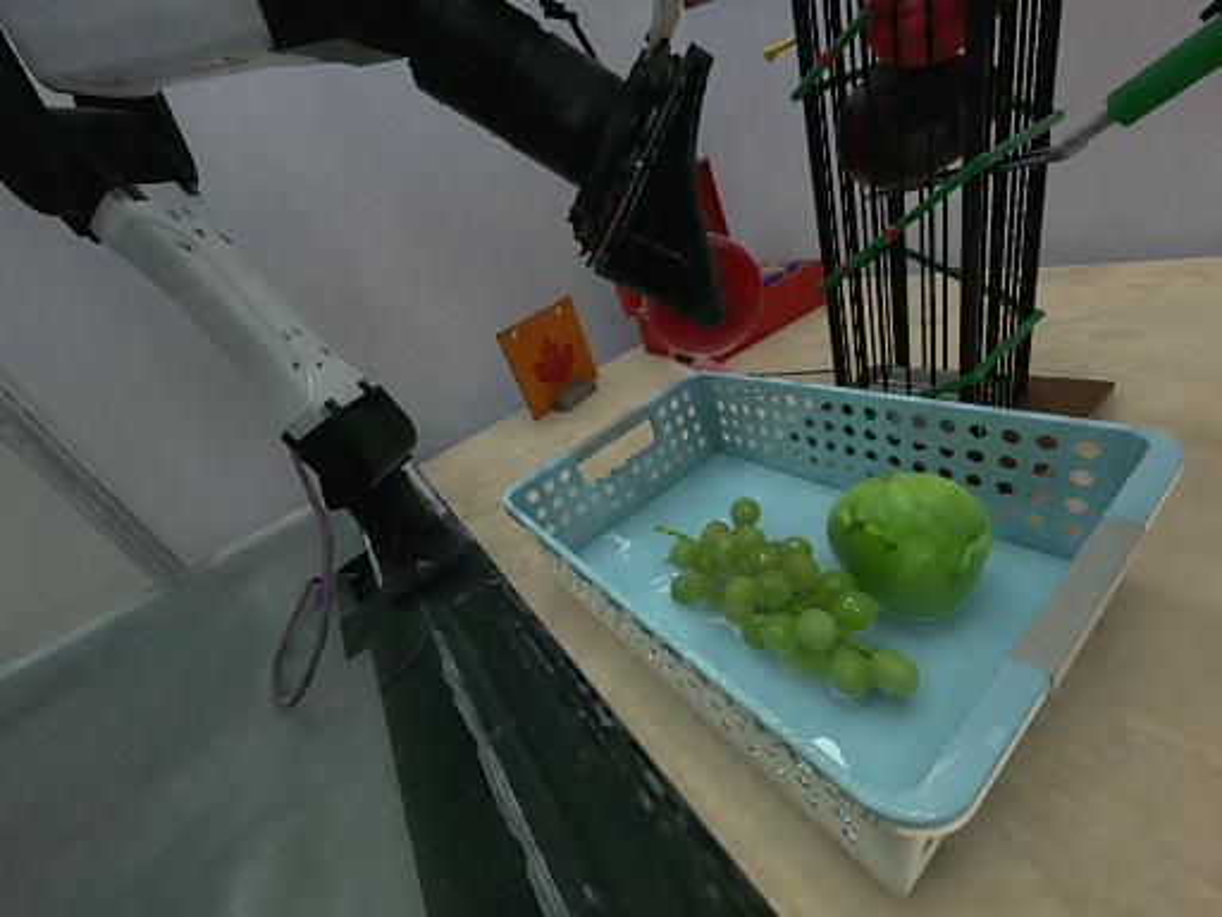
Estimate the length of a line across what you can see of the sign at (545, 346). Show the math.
Real size ~ 11.3 cm
Edge pixels: (531, 315), (565, 388)
Apparent size = sqrt((565 - 531)**2 + (388 - 315)**2) = 81 px
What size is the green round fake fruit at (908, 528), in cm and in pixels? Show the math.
Real size ~ 7.2 cm
Edge pixels: (908, 472), (908, 620)
Apparent size = 620 - 472 = 148 px
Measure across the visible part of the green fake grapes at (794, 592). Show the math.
Real size ~ 5.8 cm
Edge pixels: (758, 651), (814, 561)
Apparent size = sqrt((814 - 758)**2 + (651 - 561)**2) = 106 px
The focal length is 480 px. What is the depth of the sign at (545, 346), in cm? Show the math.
Distance = focal length * real size / apparent size = 480 * 11.3 / 81 = 67.0 cm
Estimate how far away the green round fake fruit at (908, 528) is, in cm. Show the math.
Distance = focal length * real size / apparent size = 480 * 7.2 / 148 = 23.4 cm
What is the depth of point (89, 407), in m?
0.559
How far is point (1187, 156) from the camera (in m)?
0.478
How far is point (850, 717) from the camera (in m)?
0.219
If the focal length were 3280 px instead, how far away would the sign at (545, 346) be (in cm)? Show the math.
Distance = focal length * real size / apparent size = 3280 * 11.3 / 81 = 457.6 cm
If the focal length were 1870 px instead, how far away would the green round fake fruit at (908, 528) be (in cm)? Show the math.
Distance = focal length * real size / apparent size = 1870 * 7.2 / 148 = 91.0 cm
